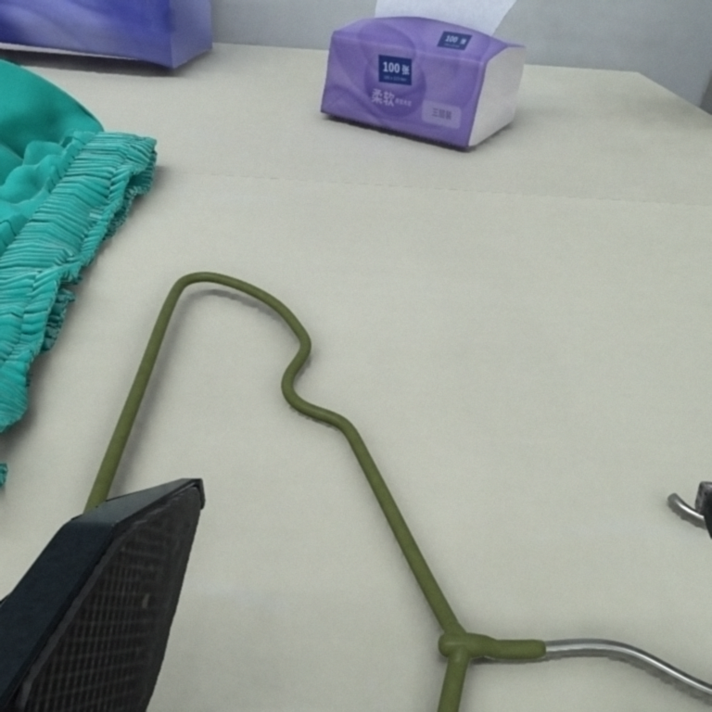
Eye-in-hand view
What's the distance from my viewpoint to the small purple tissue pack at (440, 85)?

40.4cm from the camera.

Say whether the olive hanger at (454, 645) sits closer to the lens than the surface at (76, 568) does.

No.

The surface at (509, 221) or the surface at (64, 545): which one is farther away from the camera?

It's the surface at (509, 221).

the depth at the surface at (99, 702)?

It's about 7.0cm away.

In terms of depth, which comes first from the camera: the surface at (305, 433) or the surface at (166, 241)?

The surface at (305, 433) is closer.

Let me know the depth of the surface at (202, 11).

About 58.5cm from the camera.

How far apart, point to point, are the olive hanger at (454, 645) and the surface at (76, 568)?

It's about 8.6cm.

